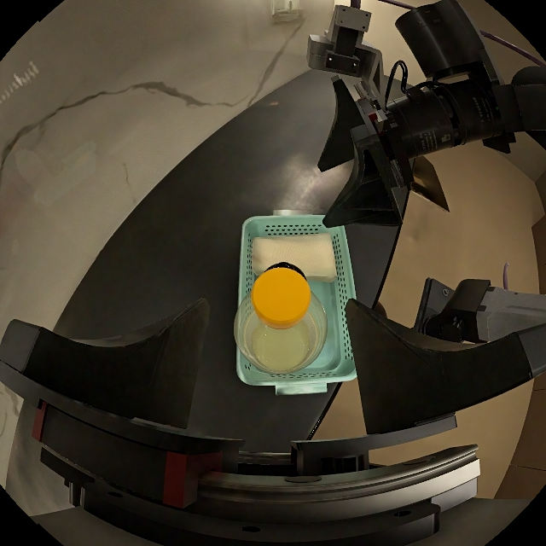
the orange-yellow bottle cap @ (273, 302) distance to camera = 12.5 centimeters
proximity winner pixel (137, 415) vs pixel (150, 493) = pixel (150, 493)
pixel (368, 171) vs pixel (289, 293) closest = pixel (289, 293)
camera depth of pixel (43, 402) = 2.3 centimeters
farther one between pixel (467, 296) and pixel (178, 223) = pixel (178, 223)
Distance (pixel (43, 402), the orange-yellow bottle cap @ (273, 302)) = 11.0 centimeters
